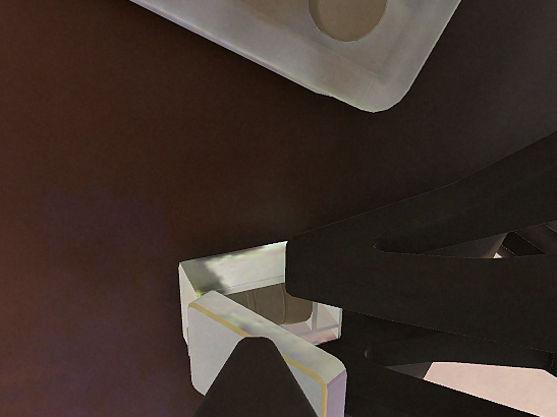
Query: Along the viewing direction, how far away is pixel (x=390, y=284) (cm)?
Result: 10.4
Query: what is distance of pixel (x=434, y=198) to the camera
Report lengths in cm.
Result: 12.5
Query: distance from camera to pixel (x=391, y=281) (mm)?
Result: 104
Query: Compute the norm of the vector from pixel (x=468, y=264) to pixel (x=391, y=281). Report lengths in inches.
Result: 0.5
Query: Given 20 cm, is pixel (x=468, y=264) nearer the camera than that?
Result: Yes
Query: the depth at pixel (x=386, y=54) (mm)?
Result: 105
